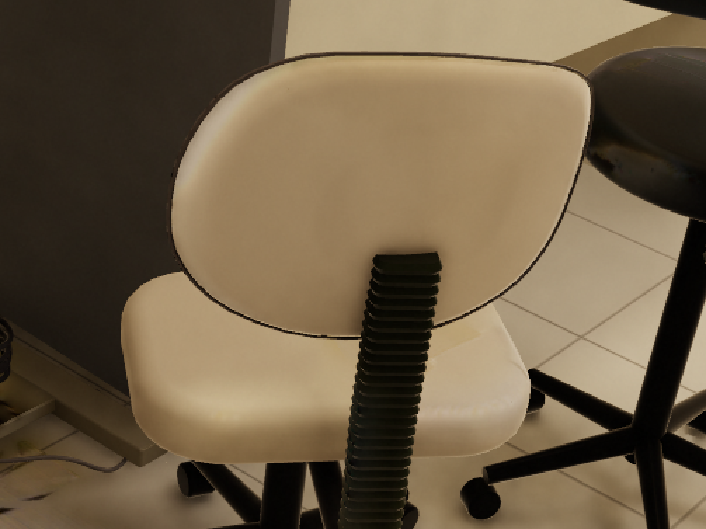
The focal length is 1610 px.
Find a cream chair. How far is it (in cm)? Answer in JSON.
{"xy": [330, 289], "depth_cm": 135.9}
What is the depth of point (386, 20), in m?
2.07
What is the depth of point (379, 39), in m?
2.08
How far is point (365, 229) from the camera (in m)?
1.31
